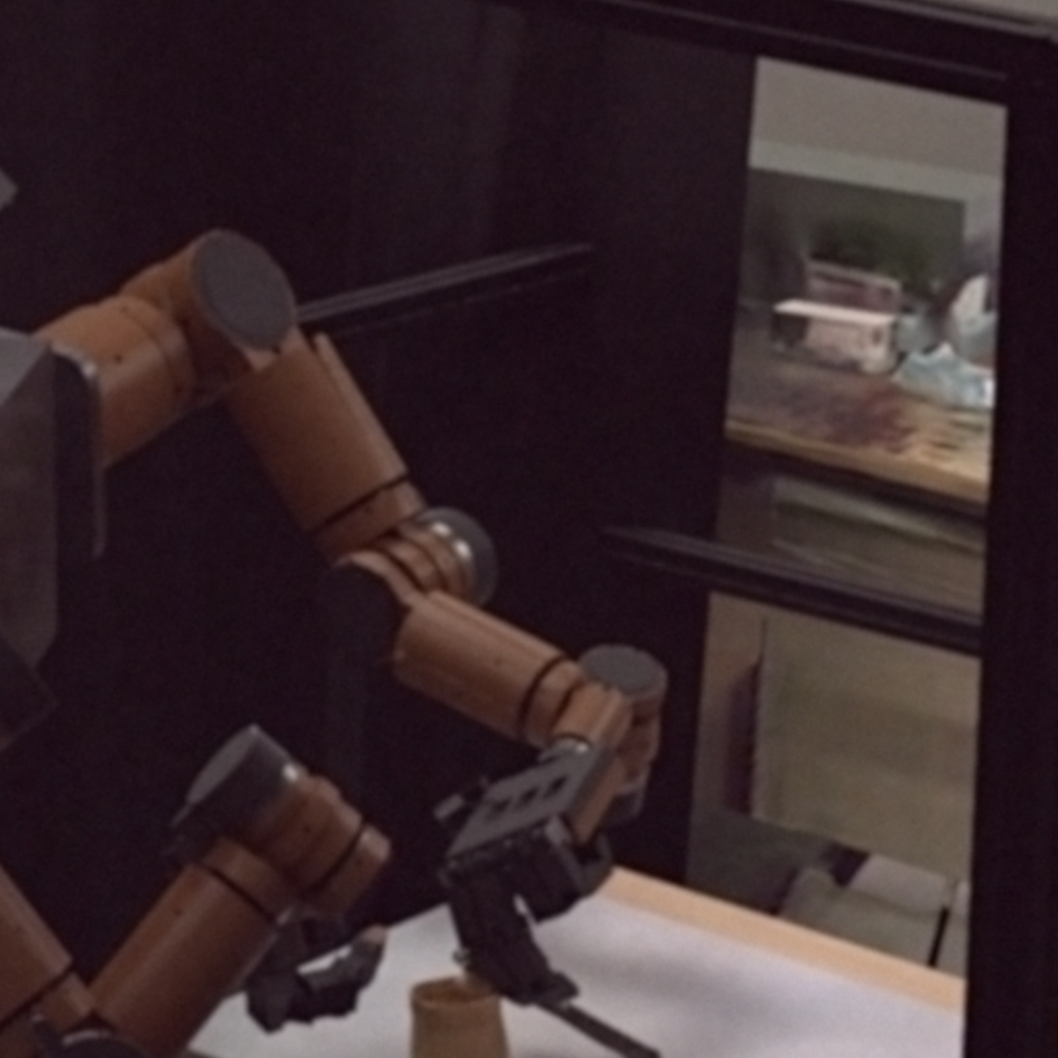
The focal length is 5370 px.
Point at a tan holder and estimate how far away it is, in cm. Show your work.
Pixel: (472, 1032)
Edge pixels: (411, 1028), (505, 1028)
Span in the image = 505 − 411 = 94 px
True span ≈ 7.9 cm
Distance from the camera = focal length × true span ÷ span in the image = 5370 × 7.9 ÷ 94 = 451.3 cm
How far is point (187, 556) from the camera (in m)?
5.946
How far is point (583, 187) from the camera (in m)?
5.658
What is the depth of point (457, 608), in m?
4.736
